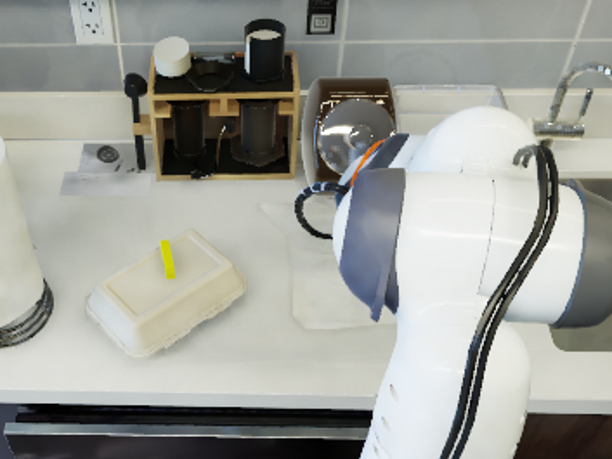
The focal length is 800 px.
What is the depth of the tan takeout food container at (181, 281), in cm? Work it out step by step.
Physical span ~ 22.0 cm
Opposite edges: (105, 333), (223, 254)
Apparent span = sqrt((223 - 105)**2 + (333 - 254)**2) = 142 px
Distance = focal length * physical span / apparent span = 800 * 22.0 / 142 = 123.9 cm
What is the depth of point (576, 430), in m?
1.25
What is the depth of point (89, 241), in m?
1.41
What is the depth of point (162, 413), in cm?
122.9
